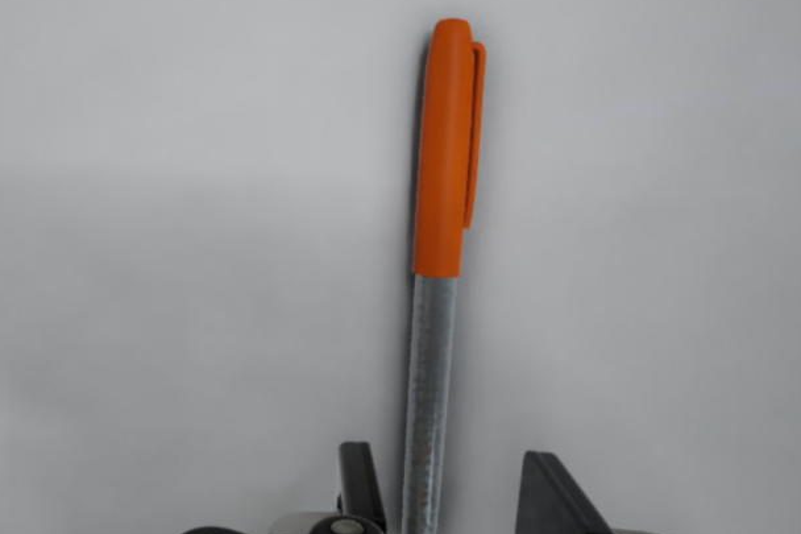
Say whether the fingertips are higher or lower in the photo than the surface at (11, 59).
lower

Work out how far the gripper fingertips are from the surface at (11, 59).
15.2 cm

